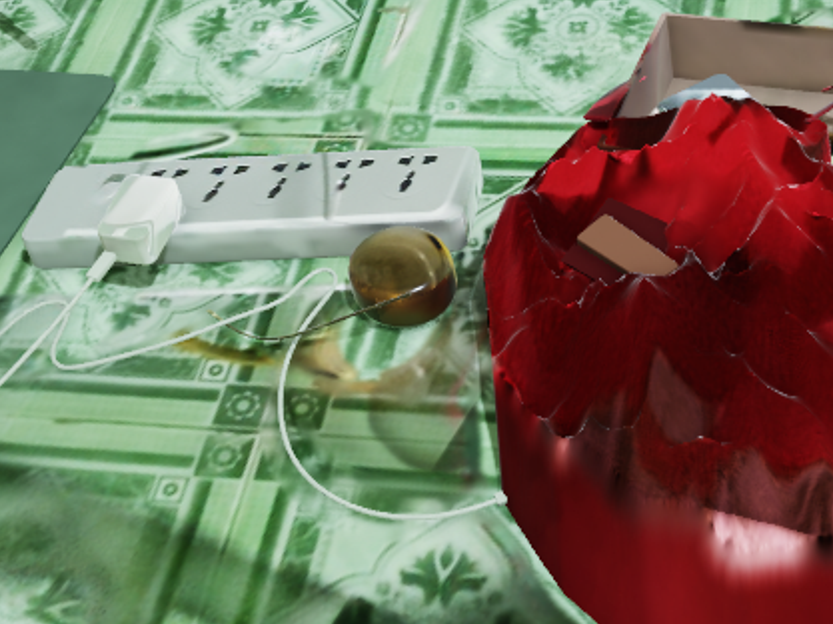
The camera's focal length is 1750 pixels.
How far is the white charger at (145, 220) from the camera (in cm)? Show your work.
Actual size ~ 5.5 cm
Endpoints: (111, 202), (169, 234)
Size in pixels = sqrt((169 - 111)**2 + (234 - 202)**2) = 66 px
Depth = focal length * actual size / size in pixels = 1750 * 5.5 / 66 = 145.8 cm
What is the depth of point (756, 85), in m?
1.533
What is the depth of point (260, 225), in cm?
145.0
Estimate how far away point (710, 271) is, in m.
1.272
